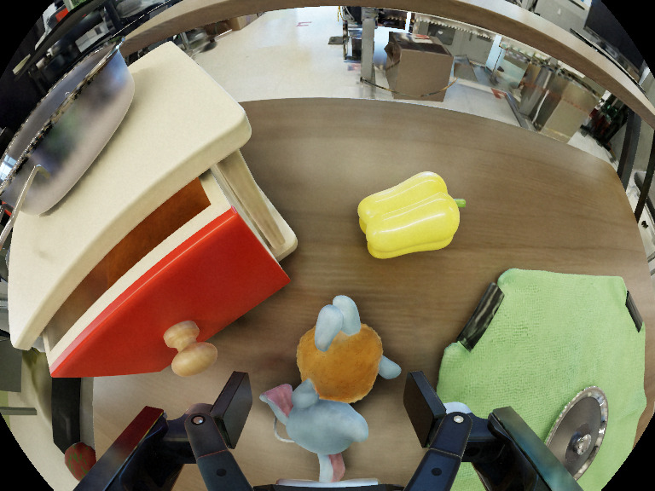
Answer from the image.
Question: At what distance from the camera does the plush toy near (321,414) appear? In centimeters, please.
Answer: 10.1 cm

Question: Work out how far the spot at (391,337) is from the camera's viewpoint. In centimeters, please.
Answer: 14.4 cm

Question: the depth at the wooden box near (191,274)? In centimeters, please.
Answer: 7.6 cm

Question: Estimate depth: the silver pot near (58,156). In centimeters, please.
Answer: 4.8 cm

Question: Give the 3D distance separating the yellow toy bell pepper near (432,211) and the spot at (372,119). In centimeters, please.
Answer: 13.5 cm

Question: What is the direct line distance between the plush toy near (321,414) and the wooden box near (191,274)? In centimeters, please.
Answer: 8.5 cm

